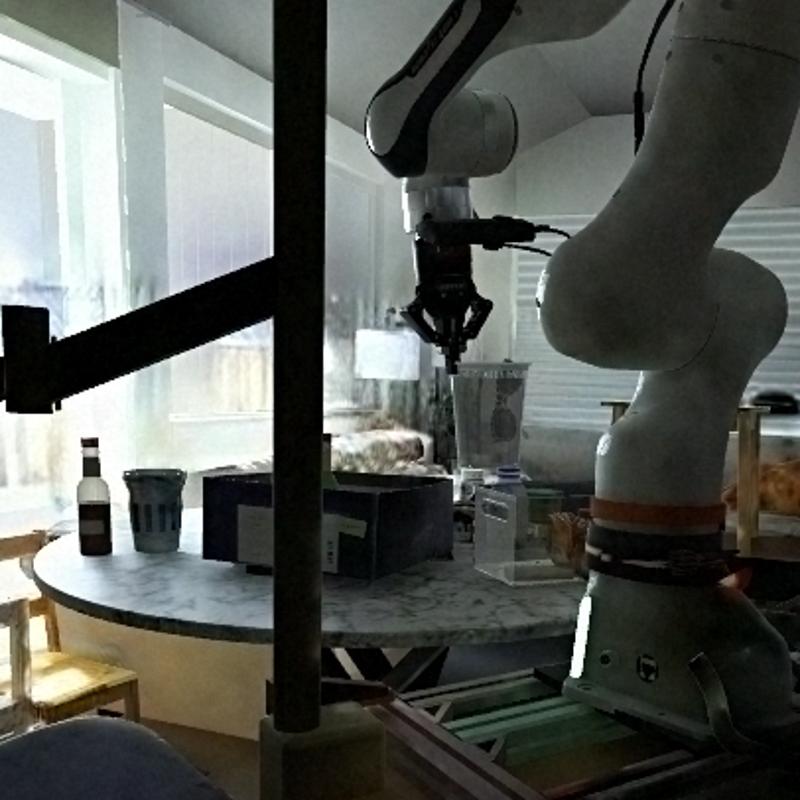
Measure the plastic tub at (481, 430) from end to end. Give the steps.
Real size ≈ 13.9 cm
Edges: (490, 362), (490, 468)
Size in the image = 468 - 362 = 106 px
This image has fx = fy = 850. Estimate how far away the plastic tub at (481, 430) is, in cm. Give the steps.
Depth = focal length × real size / size in the image = 850 × 13.9 / 106 = 111.5 cm
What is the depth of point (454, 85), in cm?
87.2
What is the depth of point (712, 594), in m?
0.704
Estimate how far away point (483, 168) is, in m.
1.002
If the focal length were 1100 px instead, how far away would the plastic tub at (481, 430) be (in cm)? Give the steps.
Depth = focal length × real size / size in the image = 1100 × 13.9 / 106 = 144.2 cm
